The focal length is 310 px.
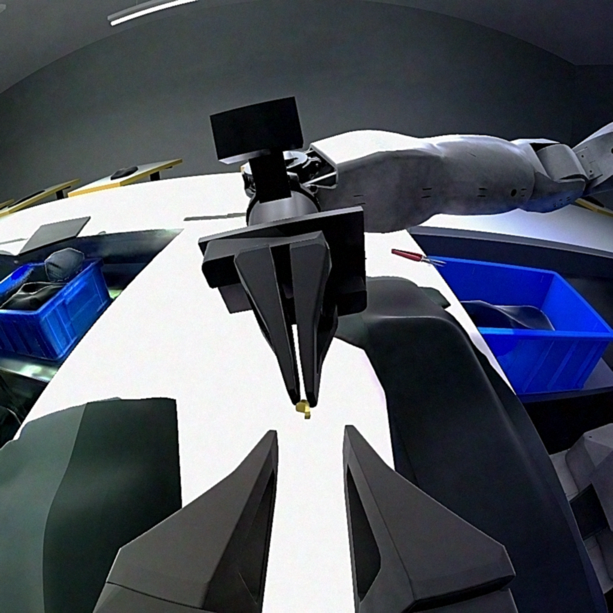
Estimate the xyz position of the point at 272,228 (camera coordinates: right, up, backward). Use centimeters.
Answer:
(-2.0, 4.6, -17.5)

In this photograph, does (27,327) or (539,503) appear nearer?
(539,503)

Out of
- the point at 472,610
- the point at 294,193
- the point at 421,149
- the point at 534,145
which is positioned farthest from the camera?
the point at 534,145

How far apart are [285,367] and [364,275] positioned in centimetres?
10.6

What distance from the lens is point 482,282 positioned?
794 millimetres

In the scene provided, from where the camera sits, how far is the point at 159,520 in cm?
16.7

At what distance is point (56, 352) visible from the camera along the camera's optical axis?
2.203 feet

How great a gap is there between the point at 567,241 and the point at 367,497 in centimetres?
128.3

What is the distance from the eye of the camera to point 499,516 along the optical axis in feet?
0.503

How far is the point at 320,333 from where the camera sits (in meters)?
0.179

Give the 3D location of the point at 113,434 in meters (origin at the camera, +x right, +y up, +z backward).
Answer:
(-0.182, -0.121, -0.232)

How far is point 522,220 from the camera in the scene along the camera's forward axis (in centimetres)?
101.1

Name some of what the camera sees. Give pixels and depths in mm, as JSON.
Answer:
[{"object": "dark flat panel", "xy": [67, 229], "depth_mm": 911}]

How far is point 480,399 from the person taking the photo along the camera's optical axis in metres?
0.242

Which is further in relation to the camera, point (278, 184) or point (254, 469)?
point (278, 184)

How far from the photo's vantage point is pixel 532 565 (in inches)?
4.57

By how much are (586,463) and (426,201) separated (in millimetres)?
904

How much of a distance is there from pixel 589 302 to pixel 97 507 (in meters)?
1.634
